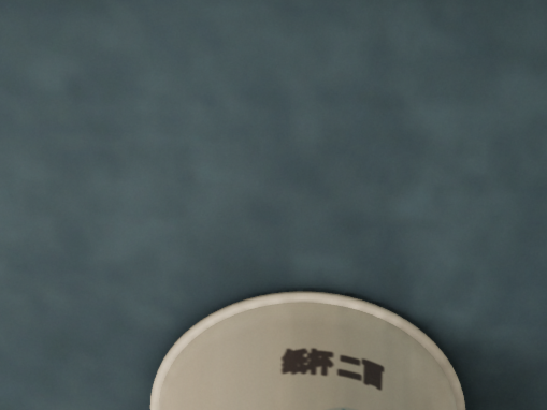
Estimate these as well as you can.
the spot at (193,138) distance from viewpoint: 256 mm.
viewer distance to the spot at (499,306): 277 mm.
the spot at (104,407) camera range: 298 mm.
